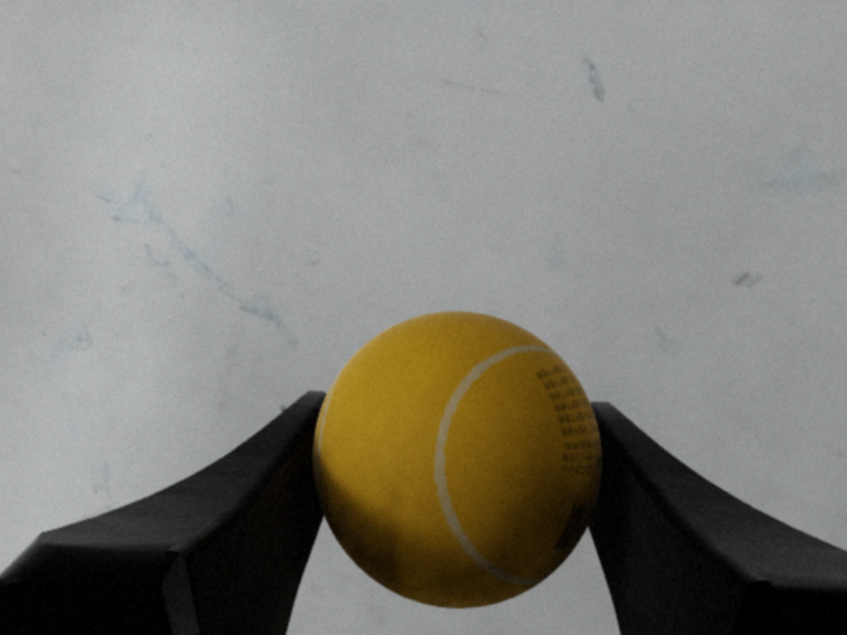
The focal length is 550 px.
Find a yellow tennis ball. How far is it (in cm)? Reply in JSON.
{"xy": [465, 468], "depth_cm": 8.7}
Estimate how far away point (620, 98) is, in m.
0.229
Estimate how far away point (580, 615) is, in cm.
23.4
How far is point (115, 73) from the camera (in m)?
0.238
